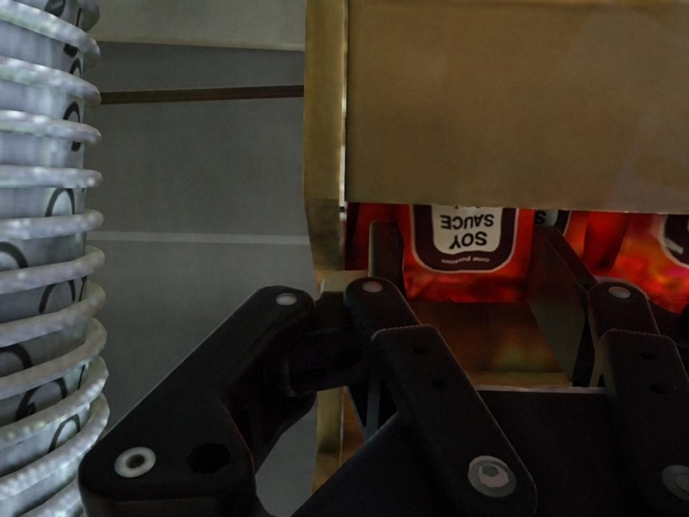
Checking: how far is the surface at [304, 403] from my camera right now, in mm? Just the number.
127

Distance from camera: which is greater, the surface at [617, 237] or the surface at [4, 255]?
surface at [617, 237]

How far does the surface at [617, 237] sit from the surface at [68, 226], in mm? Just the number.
155

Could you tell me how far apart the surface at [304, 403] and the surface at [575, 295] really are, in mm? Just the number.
65

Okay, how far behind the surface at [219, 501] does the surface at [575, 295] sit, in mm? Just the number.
53

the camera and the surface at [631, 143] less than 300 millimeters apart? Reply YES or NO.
YES

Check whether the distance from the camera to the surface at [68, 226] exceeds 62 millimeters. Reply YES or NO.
YES

